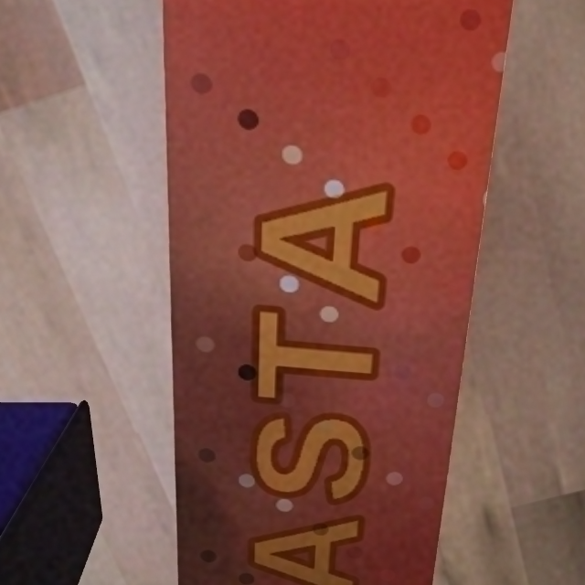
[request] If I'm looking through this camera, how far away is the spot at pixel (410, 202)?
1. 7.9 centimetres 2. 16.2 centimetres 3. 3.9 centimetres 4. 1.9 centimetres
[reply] 1
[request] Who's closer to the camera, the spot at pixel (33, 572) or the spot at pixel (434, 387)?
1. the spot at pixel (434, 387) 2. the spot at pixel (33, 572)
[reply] 2
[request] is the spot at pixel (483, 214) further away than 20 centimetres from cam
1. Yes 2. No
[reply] 2
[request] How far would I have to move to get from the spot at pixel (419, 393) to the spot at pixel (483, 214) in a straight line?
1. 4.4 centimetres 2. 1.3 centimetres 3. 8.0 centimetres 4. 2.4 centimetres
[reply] 4
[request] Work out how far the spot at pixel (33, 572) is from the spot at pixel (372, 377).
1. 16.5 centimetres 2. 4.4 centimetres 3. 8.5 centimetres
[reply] 2
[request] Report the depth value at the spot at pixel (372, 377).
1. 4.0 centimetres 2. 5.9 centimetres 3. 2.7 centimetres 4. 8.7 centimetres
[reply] 4
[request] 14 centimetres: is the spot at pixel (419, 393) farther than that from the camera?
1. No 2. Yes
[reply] 1
